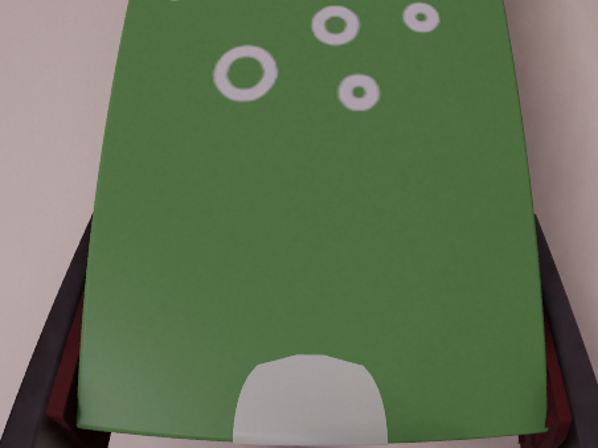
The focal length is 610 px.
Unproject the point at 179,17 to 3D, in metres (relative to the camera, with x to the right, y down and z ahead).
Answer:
(-0.023, -0.038, 0.110)

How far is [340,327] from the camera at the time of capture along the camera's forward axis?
0.093 m

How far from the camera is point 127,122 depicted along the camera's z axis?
4.10 inches

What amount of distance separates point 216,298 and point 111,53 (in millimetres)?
139

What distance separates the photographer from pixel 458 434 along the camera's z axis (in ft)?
0.287

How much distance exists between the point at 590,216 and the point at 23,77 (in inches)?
7.83

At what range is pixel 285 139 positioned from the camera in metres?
0.102

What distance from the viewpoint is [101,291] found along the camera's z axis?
96 millimetres

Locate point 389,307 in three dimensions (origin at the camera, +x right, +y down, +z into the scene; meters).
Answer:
(0.014, 0.013, 0.093)

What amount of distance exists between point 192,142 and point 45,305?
0.106m

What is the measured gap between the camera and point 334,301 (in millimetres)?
94

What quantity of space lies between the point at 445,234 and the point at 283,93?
3.7 cm

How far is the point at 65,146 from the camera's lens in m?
0.194

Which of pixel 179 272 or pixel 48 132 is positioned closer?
pixel 179 272

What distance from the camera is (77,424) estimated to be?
0.091 meters
